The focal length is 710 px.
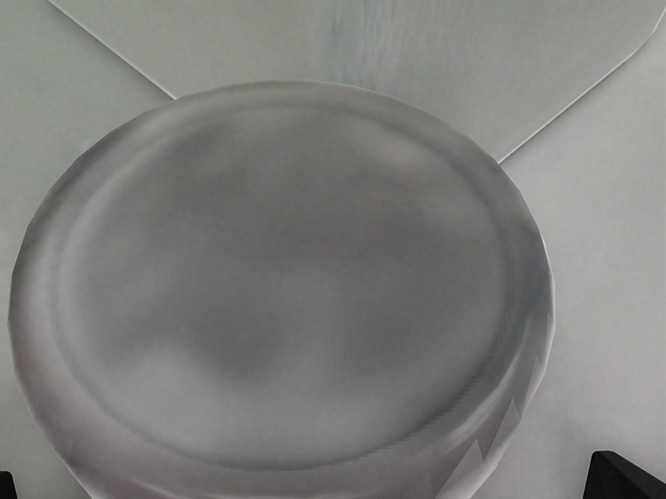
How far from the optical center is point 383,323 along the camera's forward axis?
7.3 centimetres

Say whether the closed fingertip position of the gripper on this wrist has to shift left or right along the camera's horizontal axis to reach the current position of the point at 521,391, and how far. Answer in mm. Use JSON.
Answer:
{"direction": "right", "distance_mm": 23}

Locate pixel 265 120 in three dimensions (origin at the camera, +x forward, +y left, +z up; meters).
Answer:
(0.092, 0.009, 0.017)

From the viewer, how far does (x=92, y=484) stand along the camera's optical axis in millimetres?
65

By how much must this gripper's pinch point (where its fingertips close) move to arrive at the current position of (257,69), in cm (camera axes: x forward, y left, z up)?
(3.9, 1.1, 7.6)

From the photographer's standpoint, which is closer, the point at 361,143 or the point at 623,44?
the point at 361,143

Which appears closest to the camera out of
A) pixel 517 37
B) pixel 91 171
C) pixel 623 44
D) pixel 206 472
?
pixel 206 472

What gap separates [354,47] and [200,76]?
6.0 cm

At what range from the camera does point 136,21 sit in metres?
0.182

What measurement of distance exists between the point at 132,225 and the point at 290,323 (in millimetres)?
23

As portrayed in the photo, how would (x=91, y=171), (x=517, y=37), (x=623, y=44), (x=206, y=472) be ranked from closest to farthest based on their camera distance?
(x=206, y=472) → (x=91, y=171) → (x=517, y=37) → (x=623, y=44)

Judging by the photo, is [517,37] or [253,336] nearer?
[253,336]

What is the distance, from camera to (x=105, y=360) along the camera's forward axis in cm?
7.0

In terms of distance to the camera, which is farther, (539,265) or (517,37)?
(517,37)

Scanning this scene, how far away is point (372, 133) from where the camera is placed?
9.1cm

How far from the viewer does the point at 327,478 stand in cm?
6.2

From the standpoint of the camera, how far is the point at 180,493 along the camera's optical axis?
0.061m

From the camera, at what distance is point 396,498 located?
2.47 inches

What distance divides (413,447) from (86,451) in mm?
30

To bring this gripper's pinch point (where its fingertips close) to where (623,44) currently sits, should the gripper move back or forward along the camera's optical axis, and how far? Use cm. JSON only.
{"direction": "forward", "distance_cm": 8.4}

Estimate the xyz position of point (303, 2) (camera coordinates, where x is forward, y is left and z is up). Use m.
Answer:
(0.123, 0.005, 0.043)

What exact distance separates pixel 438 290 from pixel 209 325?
0.080 ft

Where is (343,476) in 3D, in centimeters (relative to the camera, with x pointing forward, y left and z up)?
(6.2, -0.1, -2.0)

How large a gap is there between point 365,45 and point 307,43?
0.012 meters

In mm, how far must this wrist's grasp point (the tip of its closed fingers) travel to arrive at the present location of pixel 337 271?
50

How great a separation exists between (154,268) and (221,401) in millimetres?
18

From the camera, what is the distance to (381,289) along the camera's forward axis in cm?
7.5
